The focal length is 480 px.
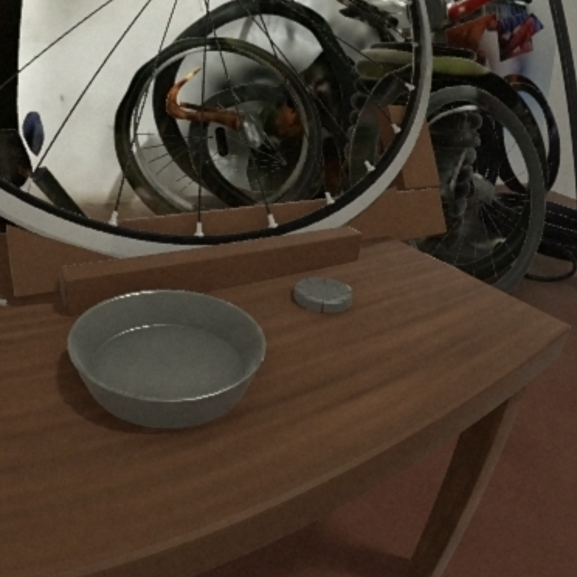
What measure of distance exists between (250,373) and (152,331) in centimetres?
8.1

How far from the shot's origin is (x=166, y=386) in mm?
228

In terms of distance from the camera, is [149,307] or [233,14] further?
[233,14]

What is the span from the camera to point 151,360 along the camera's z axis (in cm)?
24.4

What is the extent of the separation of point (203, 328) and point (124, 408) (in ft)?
0.284

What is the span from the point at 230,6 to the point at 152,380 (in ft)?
5.045

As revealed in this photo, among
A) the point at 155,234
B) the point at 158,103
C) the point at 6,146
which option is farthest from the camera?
the point at 158,103

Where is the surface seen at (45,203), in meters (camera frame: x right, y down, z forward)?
(-0.160, -0.051, 0.284)

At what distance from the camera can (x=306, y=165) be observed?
1.478 meters

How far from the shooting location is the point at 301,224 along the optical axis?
396 millimetres

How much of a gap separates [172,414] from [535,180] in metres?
1.278

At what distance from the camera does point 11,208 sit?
26.8cm

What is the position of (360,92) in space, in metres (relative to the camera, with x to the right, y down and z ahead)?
(0.223, -0.594, 1.363)

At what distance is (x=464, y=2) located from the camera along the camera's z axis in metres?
1.156

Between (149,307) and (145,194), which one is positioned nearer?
(149,307)

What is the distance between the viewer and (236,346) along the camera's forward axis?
10.36 inches

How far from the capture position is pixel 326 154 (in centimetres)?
164.7
